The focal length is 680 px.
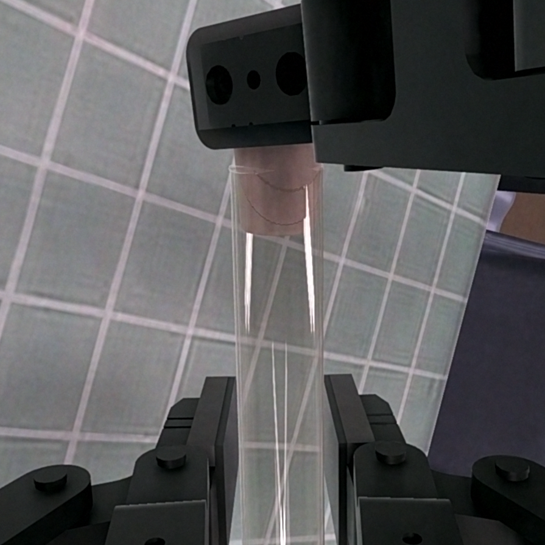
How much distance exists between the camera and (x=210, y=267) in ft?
0.937

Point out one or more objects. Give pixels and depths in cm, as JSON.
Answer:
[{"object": "clear test tube", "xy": [285, 488], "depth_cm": 14.4}]

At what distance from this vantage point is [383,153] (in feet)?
0.222

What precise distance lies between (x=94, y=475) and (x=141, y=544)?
197 mm

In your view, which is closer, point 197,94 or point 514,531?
point 514,531

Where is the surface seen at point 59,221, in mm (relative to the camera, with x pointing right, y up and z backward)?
(-75, 18, -241)

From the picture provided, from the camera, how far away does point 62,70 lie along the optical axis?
0.766 feet

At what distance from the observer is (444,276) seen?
389 mm

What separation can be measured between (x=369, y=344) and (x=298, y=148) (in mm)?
240

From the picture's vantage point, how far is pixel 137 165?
25.7 cm

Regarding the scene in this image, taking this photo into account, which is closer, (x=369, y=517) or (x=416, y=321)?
(x=369, y=517)

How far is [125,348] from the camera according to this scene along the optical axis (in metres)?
0.266

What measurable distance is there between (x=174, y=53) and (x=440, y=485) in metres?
0.199

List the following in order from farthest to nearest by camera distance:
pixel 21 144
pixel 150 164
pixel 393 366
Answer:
pixel 393 366 > pixel 150 164 > pixel 21 144

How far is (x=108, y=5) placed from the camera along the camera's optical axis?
0.787ft

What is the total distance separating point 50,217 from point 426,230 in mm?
209

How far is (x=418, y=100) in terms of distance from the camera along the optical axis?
6.0cm

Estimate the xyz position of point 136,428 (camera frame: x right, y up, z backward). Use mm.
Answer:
(-55, -63, -275)
